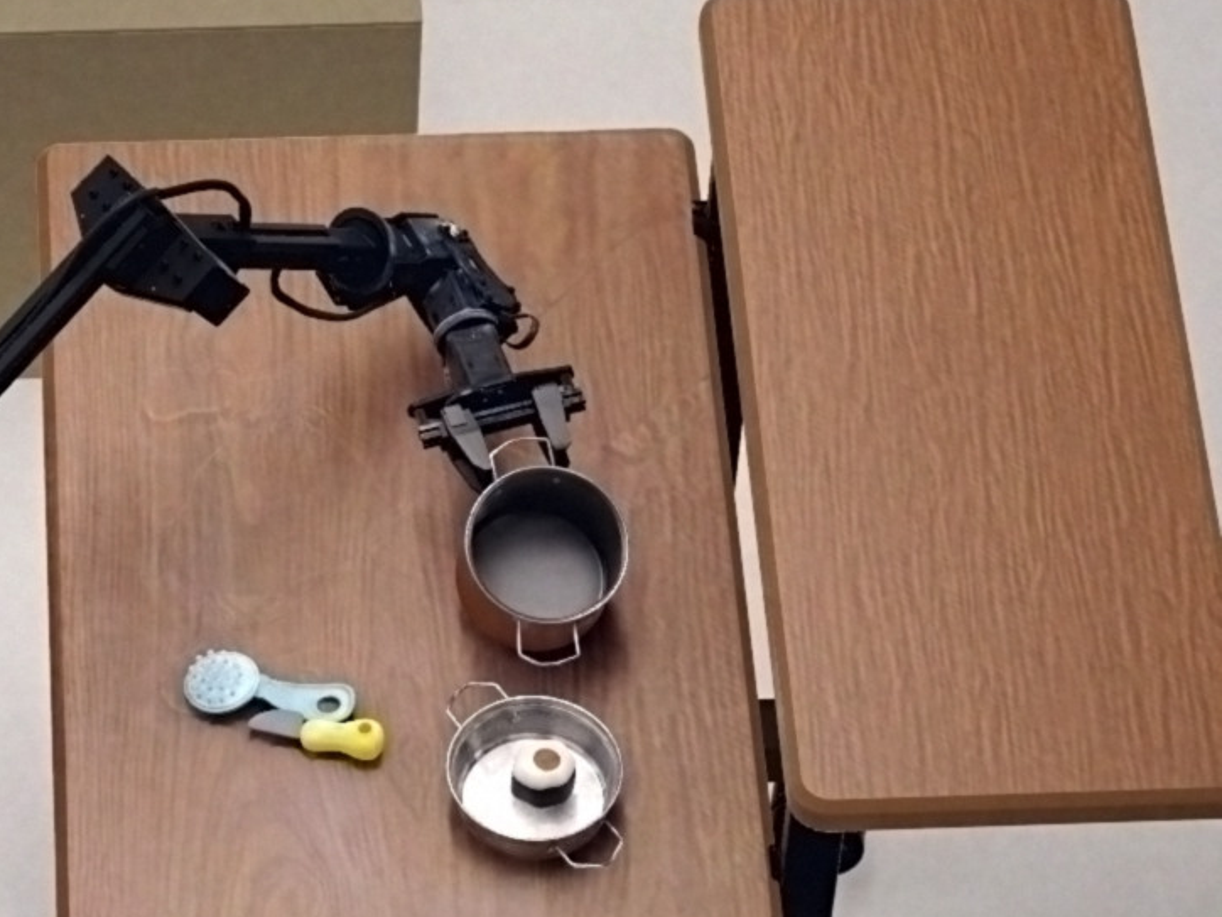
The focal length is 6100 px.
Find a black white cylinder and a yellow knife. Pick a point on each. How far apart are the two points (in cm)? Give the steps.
Black white cylinder: at (537, 777), depth ≈ 347.6 cm
Yellow knife: at (341, 738), depth ≈ 351.7 cm
Offset in the image plane ≈ 11.4 cm
Depth offset = 351.7 − 347.6 = 4.1 cm
Total distance = √(offset in the image plane² + depth offset²) = √(11.4² + 4.1²) = 12.1 cm
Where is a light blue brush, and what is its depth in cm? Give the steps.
Position in the image: (230, 676)
Opposite edges: (184, 679), (354, 692)
Apparent size = √((354 − 184)² + (692 − 679)²) = 170 px
Real size ≈ 9.9 cm
Depth = focal length × real size / apparent size = 6100 × 9.9 / 170 = 355.2 cm
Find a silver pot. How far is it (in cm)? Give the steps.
Position in the image: (593, 796)
Opposite edges: (447, 775), (622, 775)
Apparent size = 622 − 447 = 175 px
Real size ≈ 10.0 cm
Depth = focal length × real size / apparent size = 6100 × 10.0 / 175 = 348.6 cm
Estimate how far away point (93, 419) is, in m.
3.674
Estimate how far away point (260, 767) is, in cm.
352.3
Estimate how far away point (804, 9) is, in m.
3.715
